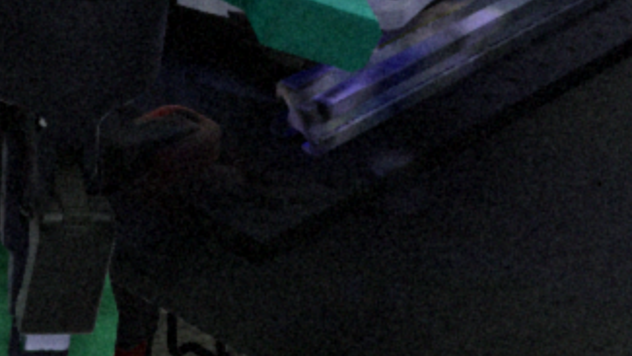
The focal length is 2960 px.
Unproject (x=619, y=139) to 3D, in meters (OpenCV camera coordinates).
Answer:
(0.147, -0.019, 1.429)

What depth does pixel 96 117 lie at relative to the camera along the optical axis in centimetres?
103.4

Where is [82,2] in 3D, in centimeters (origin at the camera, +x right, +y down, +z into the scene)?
(-7.9, -5.9, 100.8)

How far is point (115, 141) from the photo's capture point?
1.26 meters

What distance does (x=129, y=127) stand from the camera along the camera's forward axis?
1.28m

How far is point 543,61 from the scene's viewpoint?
1.46 metres

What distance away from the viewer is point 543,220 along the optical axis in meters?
1.35

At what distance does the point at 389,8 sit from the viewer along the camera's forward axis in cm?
138.6

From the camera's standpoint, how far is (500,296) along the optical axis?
1290 millimetres

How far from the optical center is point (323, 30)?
39.92 inches

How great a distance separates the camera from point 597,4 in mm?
1522
